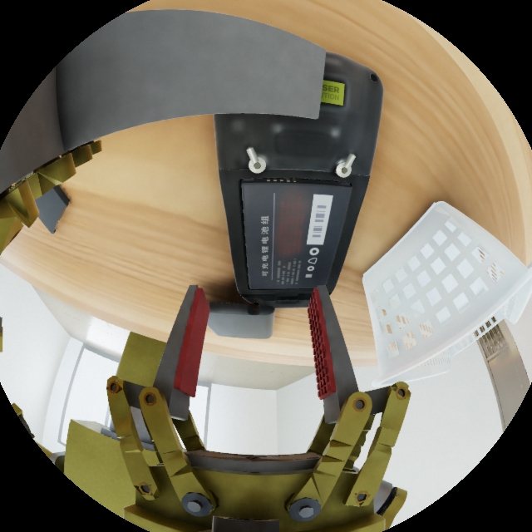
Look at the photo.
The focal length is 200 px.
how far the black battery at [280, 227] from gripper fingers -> 4.2 centimetres
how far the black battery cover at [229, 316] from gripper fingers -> 3.9 centimetres
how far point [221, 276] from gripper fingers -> 4.7 centimetres
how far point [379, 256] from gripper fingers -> 9.9 centimetres
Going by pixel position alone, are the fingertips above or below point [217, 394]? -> above
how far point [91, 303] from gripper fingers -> 23.9 centimetres
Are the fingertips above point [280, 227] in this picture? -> no
